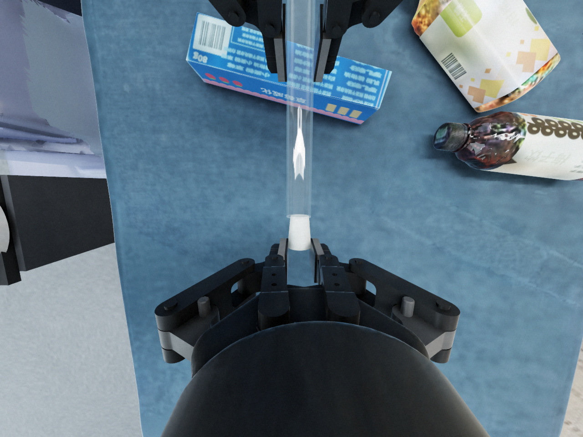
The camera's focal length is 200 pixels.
please estimate depth for the clear glass tube @ (300, 129)
a. 148 mm
b. 273 mm
c. 502 mm
d. 924 mm
Answer: a.
How far apart are point (325, 65) and point (204, 277) in real space, point to point?
a. 295 mm
b. 144 mm
Answer: a.
What is the distance between the dark brown bottle @ (496, 139) and point (164, 47), measured point to point?
a. 776 mm
b. 401 mm
Answer: b.
Which is further off, point (204, 277) or the dark brown bottle @ (496, 139)?
a. the dark brown bottle @ (496, 139)
b. point (204, 277)
Answer: b.
If you measured from the camera, would point (115, 215) or point (389, 414) be closer?
a. point (389, 414)
b. point (115, 215)
Answer: a.
Is point (325, 65) in front of point (395, 69), as seen from the camera?
a. No
b. Yes
Answer: b.
